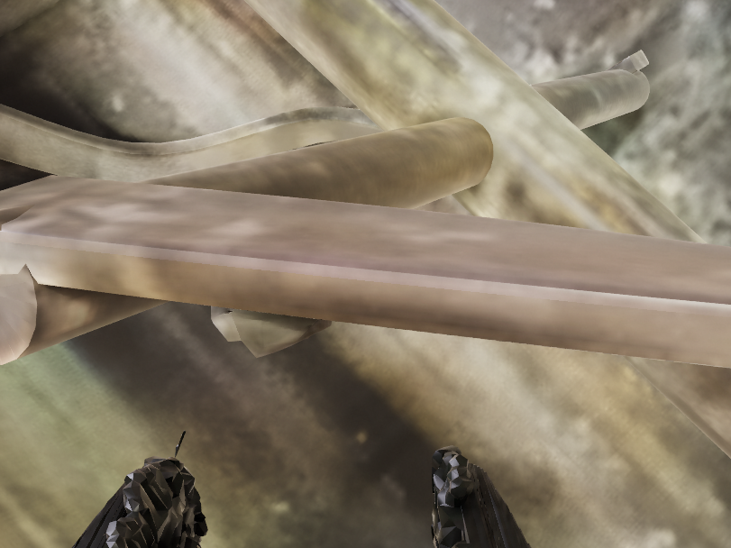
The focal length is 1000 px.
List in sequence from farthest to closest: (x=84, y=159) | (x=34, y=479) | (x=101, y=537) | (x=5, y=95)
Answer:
(x=5, y=95), (x=84, y=159), (x=34, y=479), (x=101, y=537)

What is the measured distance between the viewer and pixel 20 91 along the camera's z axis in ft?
1.452

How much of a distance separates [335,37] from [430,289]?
16.7 centimetres

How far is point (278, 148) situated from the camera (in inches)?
16.60

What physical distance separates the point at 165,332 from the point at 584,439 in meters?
0.176

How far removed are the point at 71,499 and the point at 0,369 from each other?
0.057 m

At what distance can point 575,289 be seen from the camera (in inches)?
3.41

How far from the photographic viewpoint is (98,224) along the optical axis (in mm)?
107

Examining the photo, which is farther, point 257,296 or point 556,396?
point 556,396

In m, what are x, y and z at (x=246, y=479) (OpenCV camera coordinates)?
(-0.045, 0.077, 0.373)

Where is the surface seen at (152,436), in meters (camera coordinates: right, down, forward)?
(-0.078, 0.060, 0.367)

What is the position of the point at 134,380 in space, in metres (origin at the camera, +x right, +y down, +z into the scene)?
(-0.088, 0.041, 0.380)

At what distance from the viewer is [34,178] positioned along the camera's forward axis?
0.420m

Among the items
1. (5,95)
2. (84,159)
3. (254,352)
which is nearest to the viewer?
(254,352)

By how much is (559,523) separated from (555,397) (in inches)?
2.00

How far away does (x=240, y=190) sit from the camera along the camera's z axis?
0.473 feet

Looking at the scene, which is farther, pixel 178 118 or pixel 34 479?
pixel 178 118

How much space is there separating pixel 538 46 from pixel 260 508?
0.721 feet

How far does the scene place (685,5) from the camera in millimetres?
387

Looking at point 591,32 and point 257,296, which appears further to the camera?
point 591,32

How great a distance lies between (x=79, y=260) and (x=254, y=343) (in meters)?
0.020

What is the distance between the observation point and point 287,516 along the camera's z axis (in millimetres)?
370

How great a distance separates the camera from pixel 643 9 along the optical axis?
0.396 m
